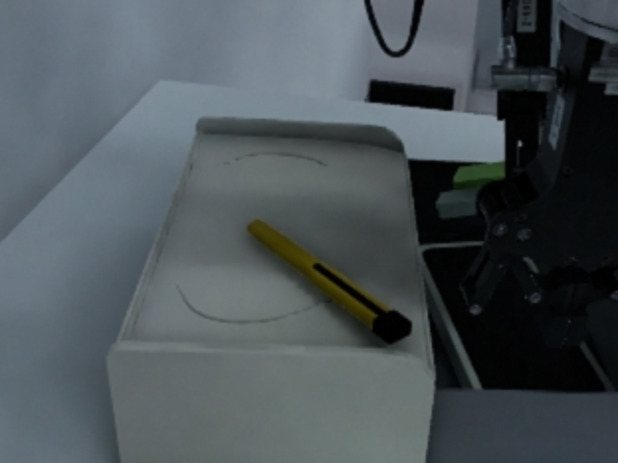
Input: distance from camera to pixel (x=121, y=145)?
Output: Approx. 698 mm
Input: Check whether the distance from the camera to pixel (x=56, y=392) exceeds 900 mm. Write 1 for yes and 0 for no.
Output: 0
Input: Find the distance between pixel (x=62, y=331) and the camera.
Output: Approx. 490 mm
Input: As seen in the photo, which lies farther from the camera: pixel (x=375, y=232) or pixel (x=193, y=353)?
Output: Pixel (x=375, y=232)
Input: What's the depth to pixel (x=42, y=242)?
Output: Approx. 570 mm
